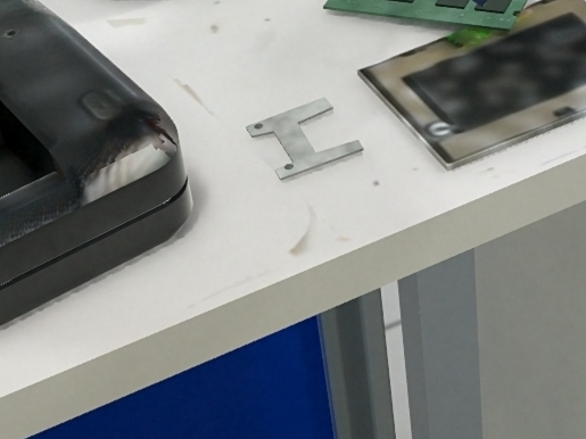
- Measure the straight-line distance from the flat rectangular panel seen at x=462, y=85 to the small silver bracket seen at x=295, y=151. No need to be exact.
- 6 cm
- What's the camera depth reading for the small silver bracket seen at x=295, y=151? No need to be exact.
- 46 cm
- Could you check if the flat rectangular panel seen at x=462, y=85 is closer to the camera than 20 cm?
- no
